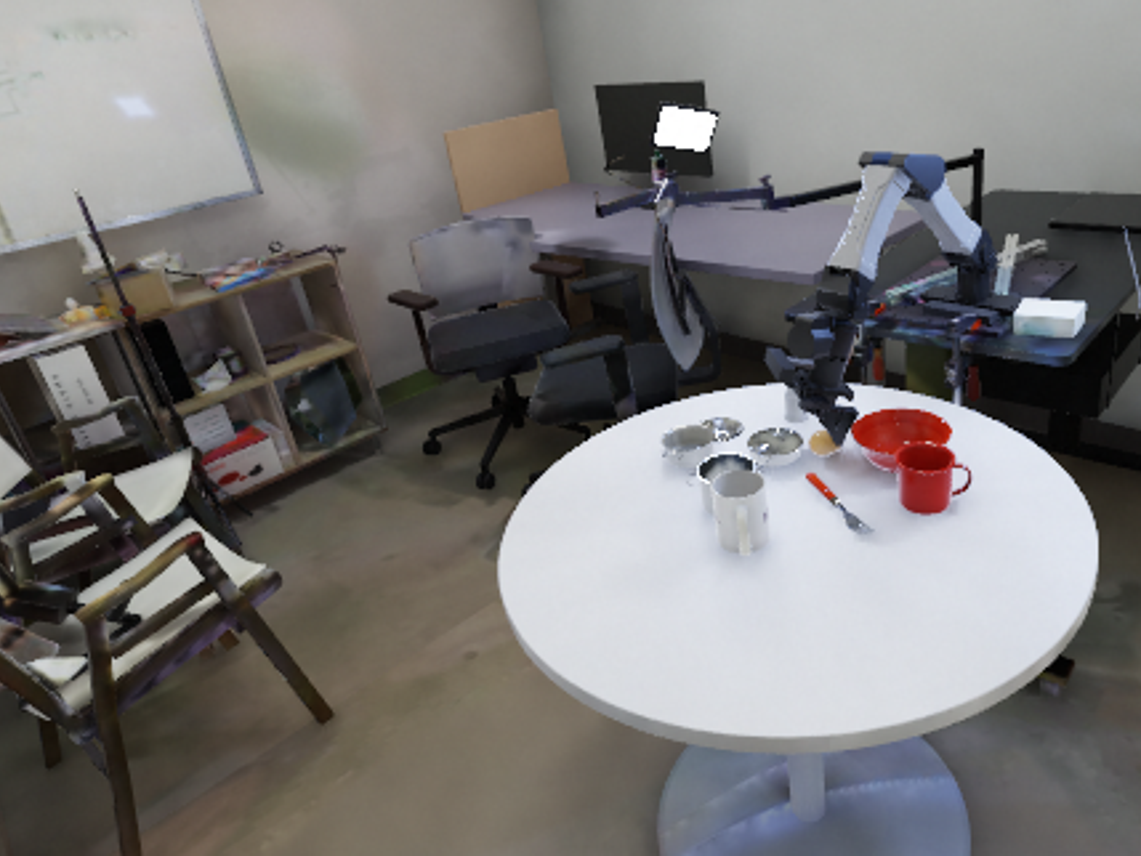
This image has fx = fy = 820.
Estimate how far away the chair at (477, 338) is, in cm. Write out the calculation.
Physical size ≈ 56.1 cm
Edge pixels: (391, 293), (535, 369)
Size in pixels = √((535 - 391)² + (369 - 293)²) = 163 px
Depth = focal length · physical size / size in pixels = 820 · 56.1 / 163 = 282.2 cm
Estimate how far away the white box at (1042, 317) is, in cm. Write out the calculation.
Physical size ≈ 12.5 cm
Edge pixels: (1013, 315), (1084, 320)
Size in pixels = √((1084 - 1013)² + (320 - 315)²) = 71 px
Depth = focal length · physical size / size in pixels = 820 · 12.5 / 71 = 144.4 cm
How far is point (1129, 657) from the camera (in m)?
1.889
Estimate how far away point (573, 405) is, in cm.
243.9
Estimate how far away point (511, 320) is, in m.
2.954
